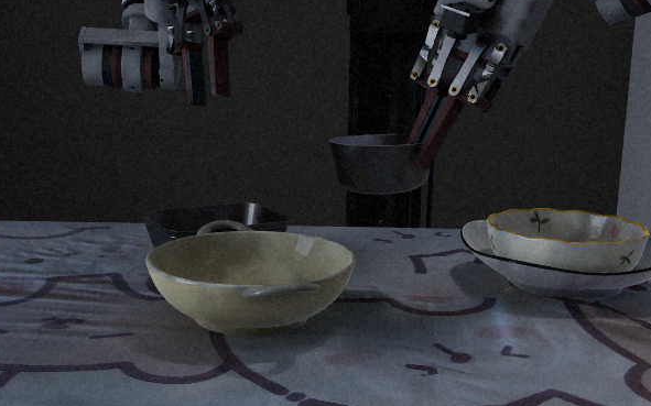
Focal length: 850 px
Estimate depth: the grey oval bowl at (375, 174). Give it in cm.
72.4 centimetres

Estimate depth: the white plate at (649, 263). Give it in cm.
82.3 centimetres

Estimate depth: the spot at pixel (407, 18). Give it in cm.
147.8 centimetres

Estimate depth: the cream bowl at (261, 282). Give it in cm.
76.6 centimetres

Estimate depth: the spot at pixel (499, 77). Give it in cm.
72.9 centimetres

